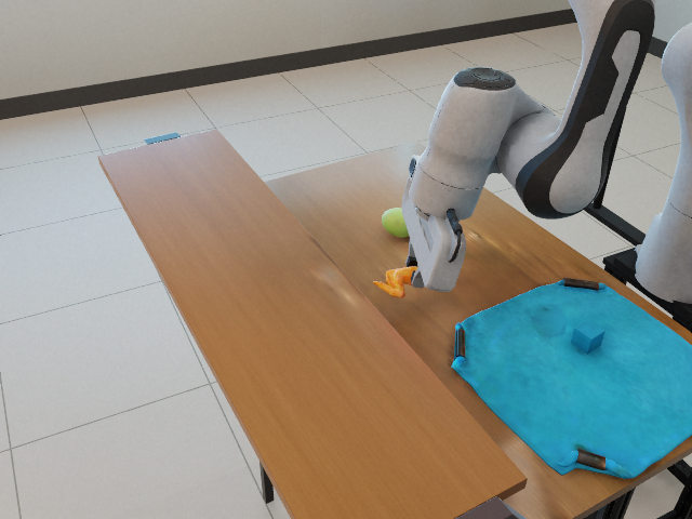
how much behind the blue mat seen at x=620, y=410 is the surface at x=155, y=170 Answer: Looks like 8.7 inches.
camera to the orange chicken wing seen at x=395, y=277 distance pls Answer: It's roughly 39.0 inches from the lens.
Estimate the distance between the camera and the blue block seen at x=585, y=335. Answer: The camera is 36.7 inches from the blue block seen at x=585, y=335.
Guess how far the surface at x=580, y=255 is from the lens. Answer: I'd estimate 44.5 inches.
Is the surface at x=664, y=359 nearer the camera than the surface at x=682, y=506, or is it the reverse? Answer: Going with the surface at x=664, y=359.
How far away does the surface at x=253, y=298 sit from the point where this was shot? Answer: About 33.0 inches from the camera.
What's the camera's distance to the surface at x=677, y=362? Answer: 36.7 inches or so.
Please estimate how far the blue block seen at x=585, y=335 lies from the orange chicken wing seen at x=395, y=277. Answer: I get 10.3 inches.
